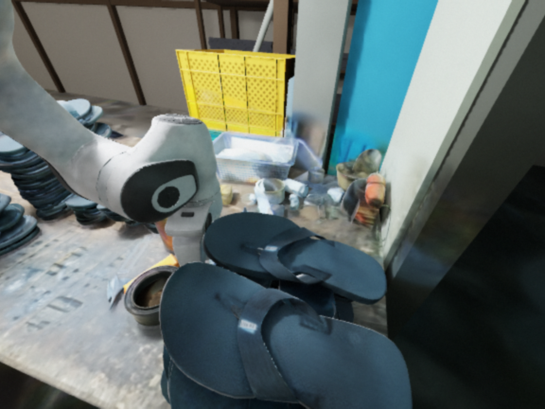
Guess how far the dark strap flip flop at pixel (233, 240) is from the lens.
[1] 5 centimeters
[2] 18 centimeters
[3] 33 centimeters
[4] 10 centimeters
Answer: 3
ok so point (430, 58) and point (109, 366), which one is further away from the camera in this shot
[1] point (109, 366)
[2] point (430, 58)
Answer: 2
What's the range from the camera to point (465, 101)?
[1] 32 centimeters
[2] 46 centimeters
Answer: 1
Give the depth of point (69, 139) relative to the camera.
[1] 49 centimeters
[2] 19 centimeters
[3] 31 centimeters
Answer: 3
